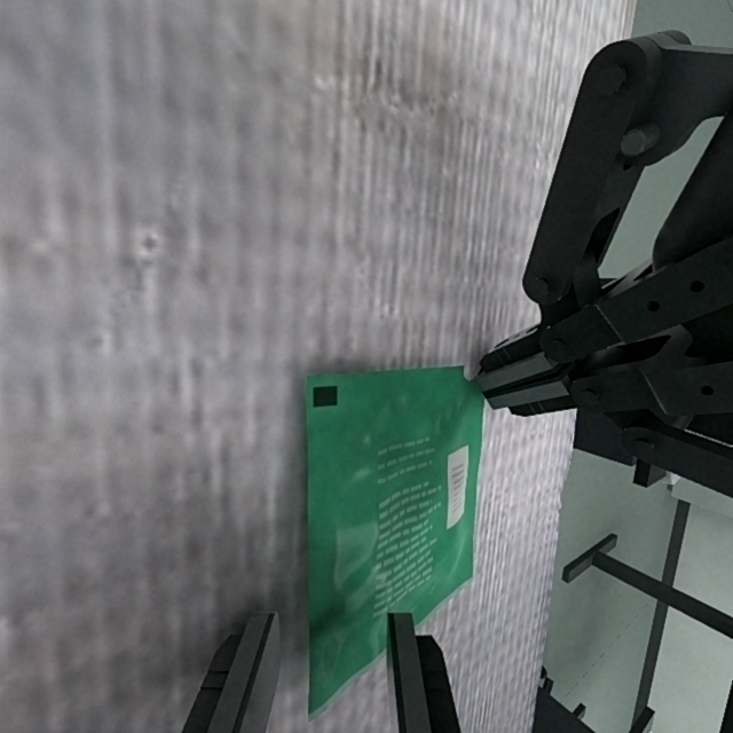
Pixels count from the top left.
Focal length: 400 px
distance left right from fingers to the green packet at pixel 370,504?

right 11 mm

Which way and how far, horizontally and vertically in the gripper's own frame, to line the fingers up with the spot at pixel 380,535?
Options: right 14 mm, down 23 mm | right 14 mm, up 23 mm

right 14 mm, up 23 mm

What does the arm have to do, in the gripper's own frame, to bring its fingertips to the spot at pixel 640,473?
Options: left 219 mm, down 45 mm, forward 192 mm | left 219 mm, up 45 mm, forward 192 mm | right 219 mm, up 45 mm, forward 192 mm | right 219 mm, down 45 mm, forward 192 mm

right 219 mm, down 45 mm, forward 192 mm

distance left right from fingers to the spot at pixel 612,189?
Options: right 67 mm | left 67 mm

right 67 mm

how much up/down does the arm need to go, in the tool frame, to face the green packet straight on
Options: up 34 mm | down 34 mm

up 34 mm

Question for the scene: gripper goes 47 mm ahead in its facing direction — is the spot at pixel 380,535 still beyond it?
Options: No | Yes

No

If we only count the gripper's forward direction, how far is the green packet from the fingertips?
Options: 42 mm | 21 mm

21 mm

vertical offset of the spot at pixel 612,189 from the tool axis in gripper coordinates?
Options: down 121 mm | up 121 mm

up 121 mm

